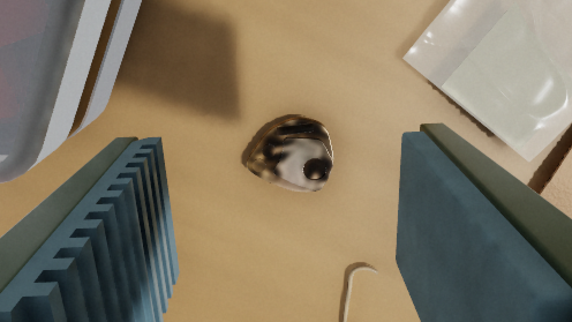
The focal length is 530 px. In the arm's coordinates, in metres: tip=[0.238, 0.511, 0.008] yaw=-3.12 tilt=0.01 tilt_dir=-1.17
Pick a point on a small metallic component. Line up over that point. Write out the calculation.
Small metallic component: at (302, 166)
Spot straight below the gripper: (279, 129)
Error right in the picture ~ 0.005 m
Error up in the picture ~ -0.010 m
Picture right, in the arm's axes = (cos(yaw), sin(yaw)) = (cos(-3.12), sin(-3.12)) = (-1.000, -0.022)
Picture up, in the arm's axes = (-sin(yaw), cos(yaw)) = (0.022, -1.000)
Move = error right * picture right + error up * picture up = 0.005 * (-1.000, -0.022) + (-0.010) * (0.022, -1.000) = (-0.005, 0.010) m
New position = tip + move = (0.238, 0.511) + (-0.005, 0.010) = (0.233, 0.521) m
Length of the move = sqrt((-0.005)**2 + 0.010**2) = 0.011 m
Lined up to begin with (within 0.02 m)? 0.011 < 0.02, so yes
